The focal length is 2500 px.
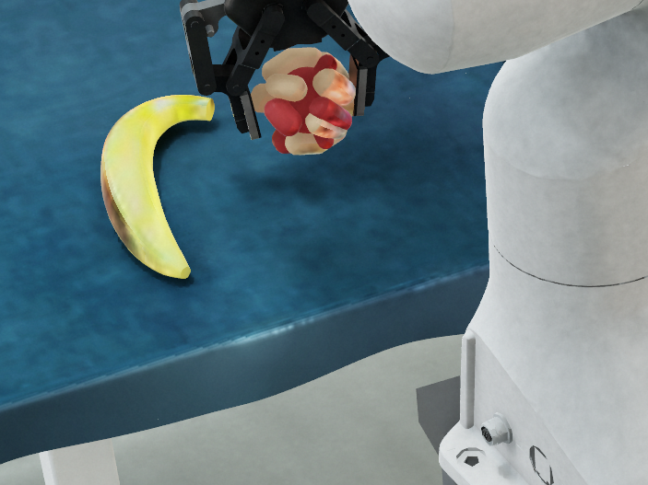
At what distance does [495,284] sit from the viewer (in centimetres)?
133.0

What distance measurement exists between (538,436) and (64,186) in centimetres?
46.8

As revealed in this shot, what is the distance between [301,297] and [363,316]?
0.040m

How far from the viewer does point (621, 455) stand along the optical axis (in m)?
1.279

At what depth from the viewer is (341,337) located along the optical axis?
1.554m

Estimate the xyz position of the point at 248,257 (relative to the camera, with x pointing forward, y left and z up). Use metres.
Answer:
(1.582, 0.048, -0.009)

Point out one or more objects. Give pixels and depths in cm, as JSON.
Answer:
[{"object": "yellow banana", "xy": [137, 183], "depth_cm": 159.9}]

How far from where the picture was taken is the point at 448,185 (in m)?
1.624

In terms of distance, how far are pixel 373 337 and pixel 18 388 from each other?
0.228 m

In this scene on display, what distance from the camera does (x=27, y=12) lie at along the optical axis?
6.023ft

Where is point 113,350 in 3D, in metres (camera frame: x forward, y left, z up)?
(1.521, 0.128, -0.066)

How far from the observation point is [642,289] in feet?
4.221

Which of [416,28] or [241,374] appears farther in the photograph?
[241,374]

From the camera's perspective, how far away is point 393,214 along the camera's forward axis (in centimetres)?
160.4

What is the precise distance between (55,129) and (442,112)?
0.266 meters

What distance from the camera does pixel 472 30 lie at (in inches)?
44.88

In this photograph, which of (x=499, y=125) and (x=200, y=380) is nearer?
(x=499, y=125)

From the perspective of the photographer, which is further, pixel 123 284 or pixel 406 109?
pixel 406 109
